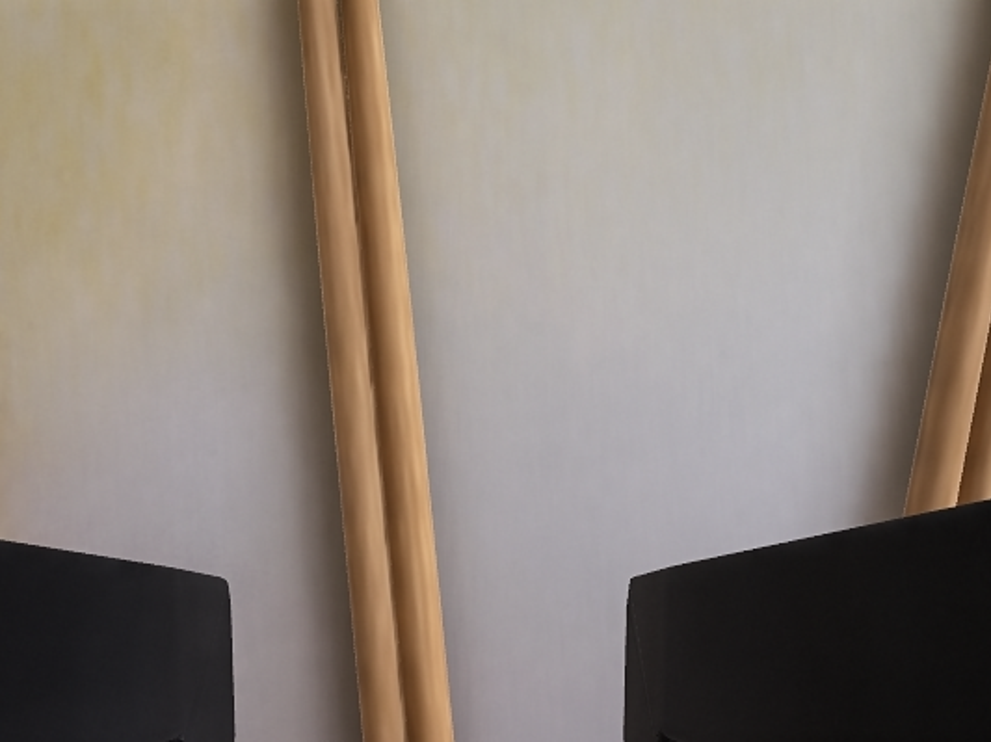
In the wrist camera view, aligning the jaws with the chopstick at (x=402, y=385) takes a move of 0.6 centimeters to the left and 0.5 centimeters up.
Relative to my fingers, point (x=952, y=250) is on my right.
Point (x=571, y=731) lies roughly 10.2 centimeters from the fingertips.
